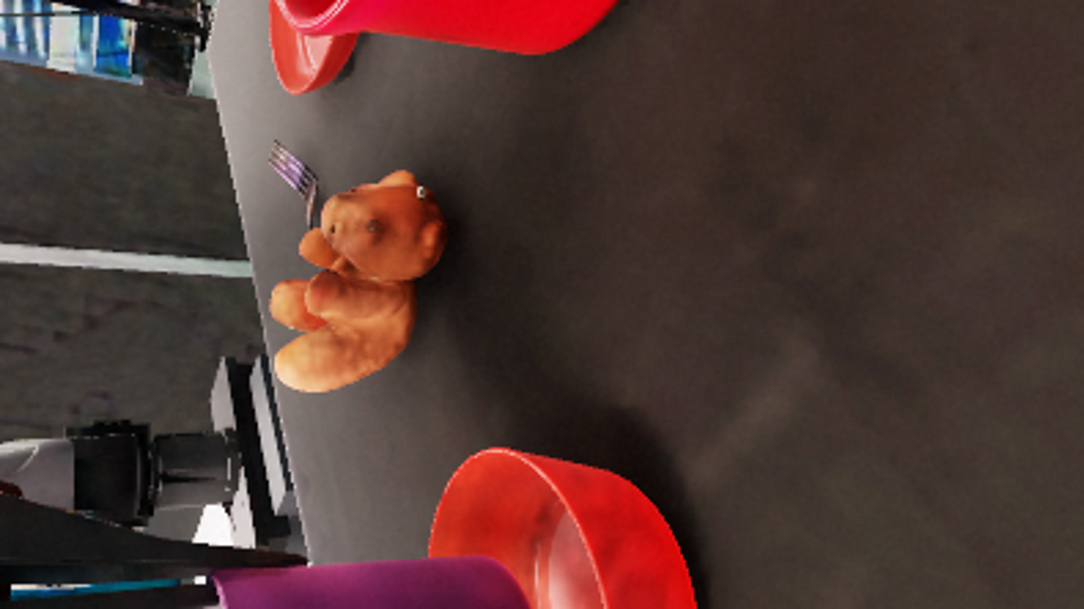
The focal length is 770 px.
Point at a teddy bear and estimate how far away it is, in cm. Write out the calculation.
Pixel: (369, 234)
Endpoints: (299, 389), (416, 183)
Apparent size = √((416 − 299)² + (389 − 183)²) = 237 px
Actual size ≈ 11.7 cm
Distance from the camera = focal length × actual size ÷ apparent size = 770 × 11.7 ÷ 237 = 38.0 cm
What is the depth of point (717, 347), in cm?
24.1
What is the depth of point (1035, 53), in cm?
16.8
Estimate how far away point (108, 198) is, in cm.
152.6
